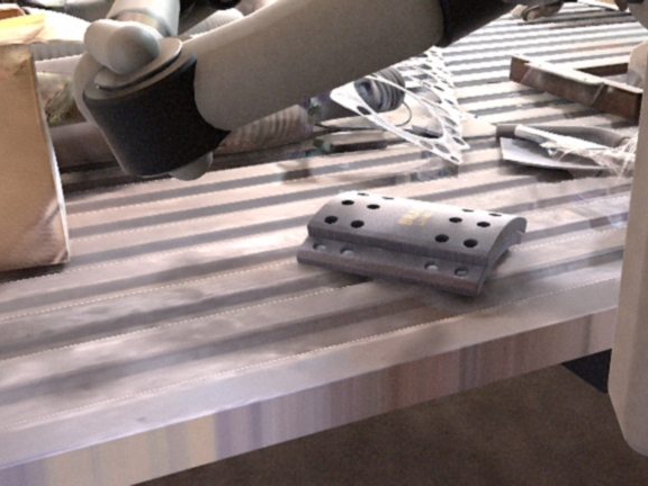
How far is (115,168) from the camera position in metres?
1.322

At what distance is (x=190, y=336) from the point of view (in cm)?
86.5

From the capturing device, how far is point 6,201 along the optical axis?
0.982m

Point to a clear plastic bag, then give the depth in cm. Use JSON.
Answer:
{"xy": [579, 159], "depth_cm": 118.2}

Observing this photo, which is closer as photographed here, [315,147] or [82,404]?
[82,404]

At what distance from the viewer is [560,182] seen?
125.5 cm

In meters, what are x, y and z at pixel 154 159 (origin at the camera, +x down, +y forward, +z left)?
(-0.055, 0.642, 0.112)

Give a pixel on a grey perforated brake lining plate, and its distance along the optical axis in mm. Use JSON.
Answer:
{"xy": [449, 224], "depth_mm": 990}

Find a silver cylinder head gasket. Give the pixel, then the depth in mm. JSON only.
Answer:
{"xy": [336, 96], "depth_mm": 1286}

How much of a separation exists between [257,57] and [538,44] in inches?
65.06

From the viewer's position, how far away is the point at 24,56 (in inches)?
37.35

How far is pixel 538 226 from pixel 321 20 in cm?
55.8

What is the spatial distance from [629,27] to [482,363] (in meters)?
1.750

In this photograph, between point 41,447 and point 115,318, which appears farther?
point 115,318

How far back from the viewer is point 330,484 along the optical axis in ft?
5.564

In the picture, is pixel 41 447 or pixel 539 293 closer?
pixel 41 447

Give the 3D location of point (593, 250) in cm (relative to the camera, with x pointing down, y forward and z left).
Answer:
(0.8, 104.3, -29.4)

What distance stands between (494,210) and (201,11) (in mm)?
442

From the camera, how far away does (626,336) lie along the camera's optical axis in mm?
659

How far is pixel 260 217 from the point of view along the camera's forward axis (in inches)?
44.98
